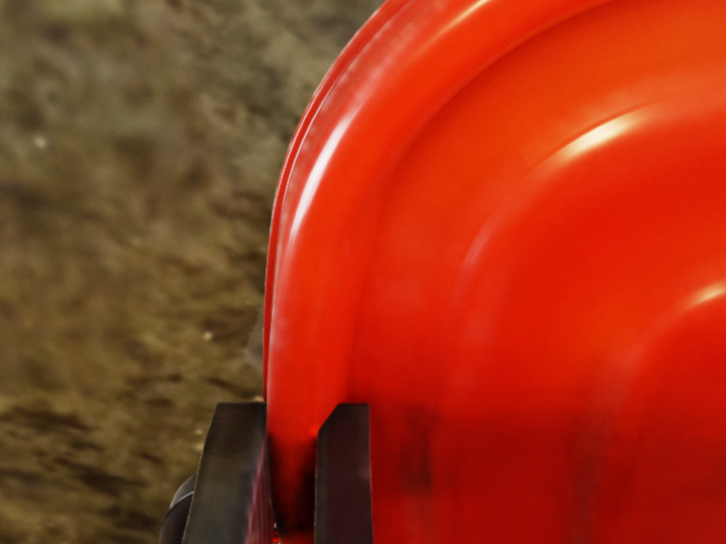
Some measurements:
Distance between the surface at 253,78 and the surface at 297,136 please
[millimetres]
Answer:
approximately 158 mm
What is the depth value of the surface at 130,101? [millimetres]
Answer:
approximately 241 mm
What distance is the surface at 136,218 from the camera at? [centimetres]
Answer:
approximately 26.4 cm
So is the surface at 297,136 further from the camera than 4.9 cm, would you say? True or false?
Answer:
true
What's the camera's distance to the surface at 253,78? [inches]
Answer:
approximately 9.3 in
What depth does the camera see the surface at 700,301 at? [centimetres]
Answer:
approximately 9.4 cm
